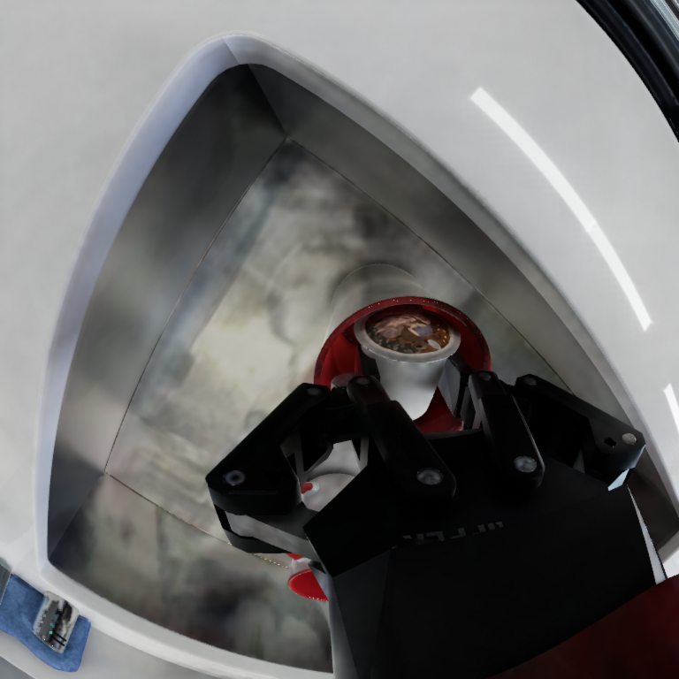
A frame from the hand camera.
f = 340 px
Depth of point (482, 204) from the viewer? [inches]

3.0 inches.

Say the depth of point (61, 281). [inches]

3.1 inches.

Point (341, 519) closer than 4.8 inches to the lens?

Yes.

